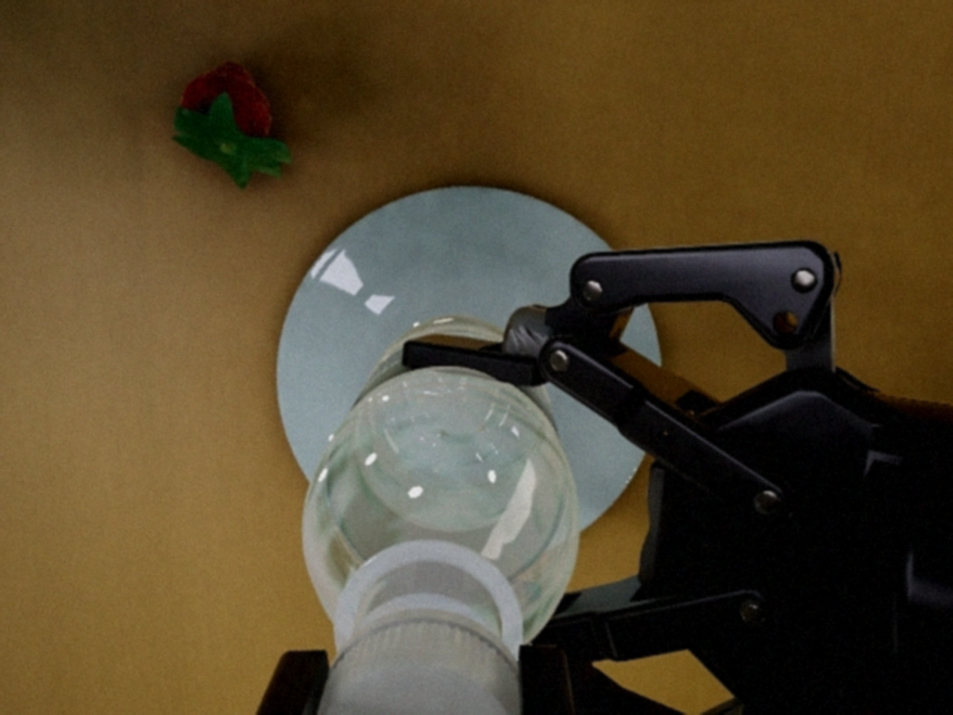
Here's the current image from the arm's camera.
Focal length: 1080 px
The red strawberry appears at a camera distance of 39.6 cm.
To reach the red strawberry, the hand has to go left.
